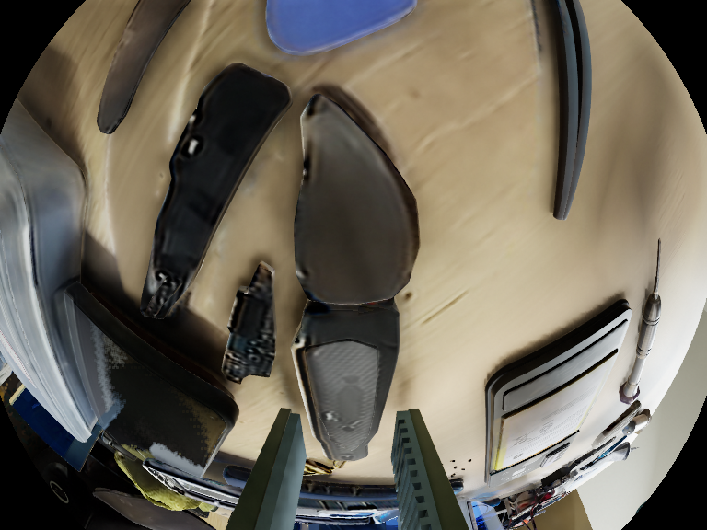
How far away does the black open phone at pixel 537,409 sit from the point where this was shot in inches? Roughly is fine. Answer in JSON. Answer: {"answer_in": 3}
How far away does the small dark circuit board at pixel 250,308 sit from the point where this was shot in inches? Roughly is fine. Answer in JSON. Answer: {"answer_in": 2}
How far away does pixel 422,122 sit from the point where this was shot in inches? Roughly is fine. Answer in JSON. Answer: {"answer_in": 2}
How far away does pixel 464,460 sit from the point where this was shot in inches? Roughly is fine. Answer in JSON. Answer: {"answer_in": 4}
How far away does pixel 498,479 sit from the point where this was shot in inches? Roughly is fine. Answer in JSON. Answer: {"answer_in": 5}
